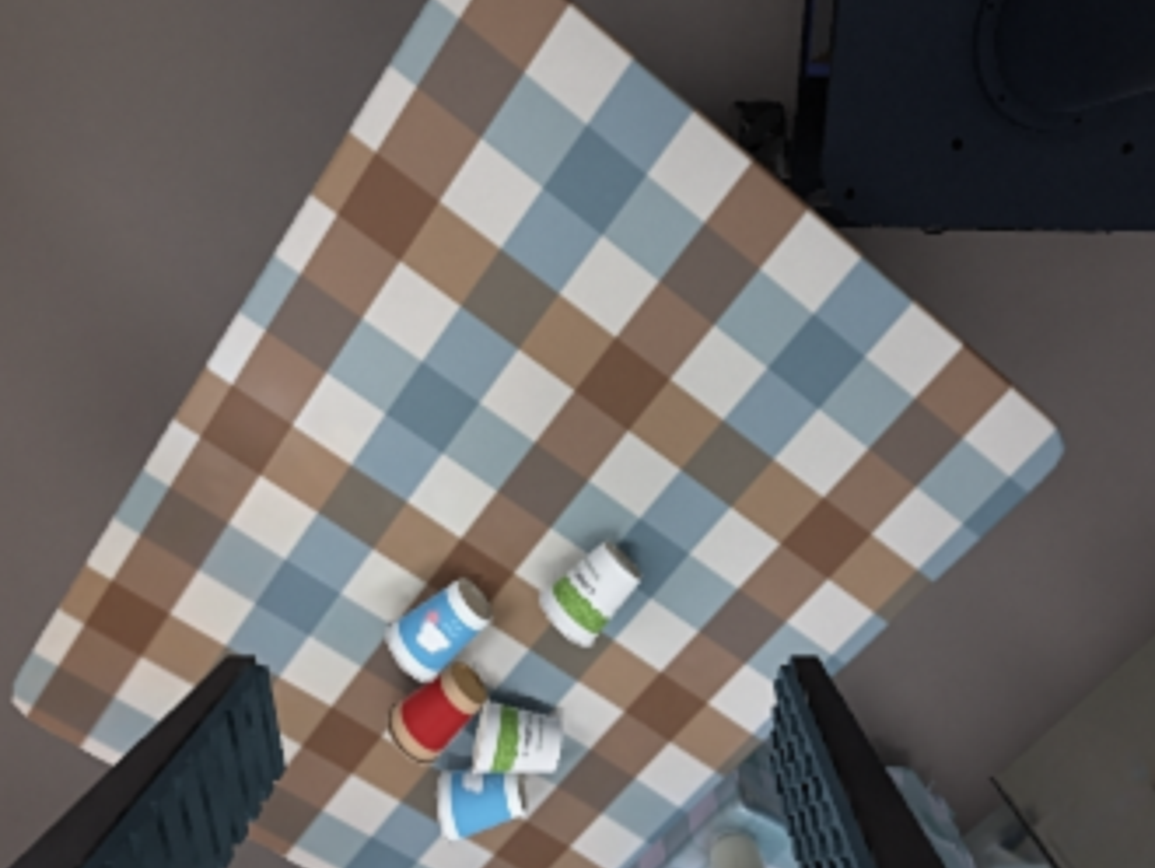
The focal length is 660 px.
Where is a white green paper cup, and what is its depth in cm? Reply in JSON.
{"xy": [603, 572], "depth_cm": 62.0}
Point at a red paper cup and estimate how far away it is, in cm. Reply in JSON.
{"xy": [407, 722], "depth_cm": 65.8}
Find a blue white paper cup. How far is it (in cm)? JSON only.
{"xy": [432, 624], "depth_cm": 62.9}
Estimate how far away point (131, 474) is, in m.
1.107
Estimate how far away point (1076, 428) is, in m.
1.097
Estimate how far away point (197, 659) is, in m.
0.701
